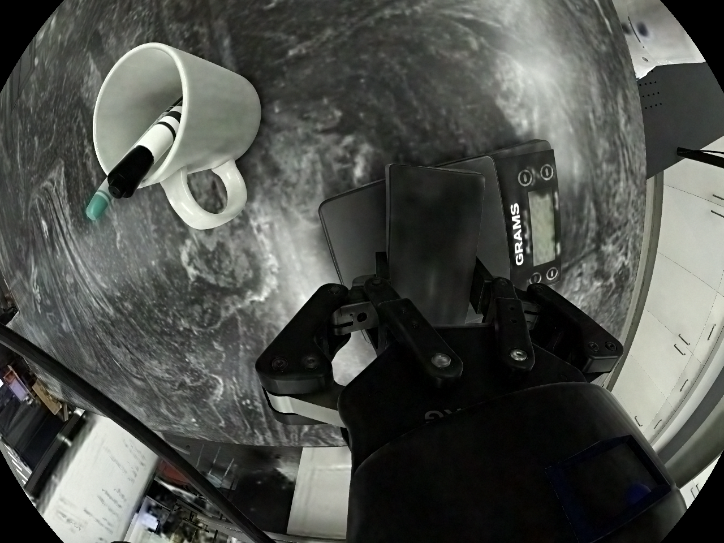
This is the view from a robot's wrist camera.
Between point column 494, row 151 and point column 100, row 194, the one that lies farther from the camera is point column 494, row 151.
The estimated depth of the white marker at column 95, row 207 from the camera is 0.088 m.
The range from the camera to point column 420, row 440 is 0.041 m.
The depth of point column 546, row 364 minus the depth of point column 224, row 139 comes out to -0.067 m.
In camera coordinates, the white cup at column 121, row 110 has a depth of 0.108 m.
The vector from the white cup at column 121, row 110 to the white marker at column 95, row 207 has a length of 0.078 m.
